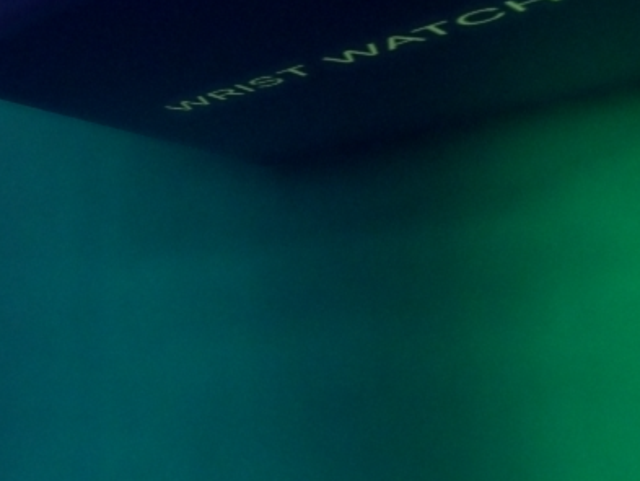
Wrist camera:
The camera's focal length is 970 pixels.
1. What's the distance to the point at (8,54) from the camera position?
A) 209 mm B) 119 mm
B
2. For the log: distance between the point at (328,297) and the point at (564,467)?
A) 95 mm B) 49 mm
B
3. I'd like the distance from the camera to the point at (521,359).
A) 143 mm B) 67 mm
A
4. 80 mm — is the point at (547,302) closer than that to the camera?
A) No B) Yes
A
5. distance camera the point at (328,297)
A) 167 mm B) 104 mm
A
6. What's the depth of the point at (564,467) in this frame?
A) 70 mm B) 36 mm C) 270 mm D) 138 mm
D
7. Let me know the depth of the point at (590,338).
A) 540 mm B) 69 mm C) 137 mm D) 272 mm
C
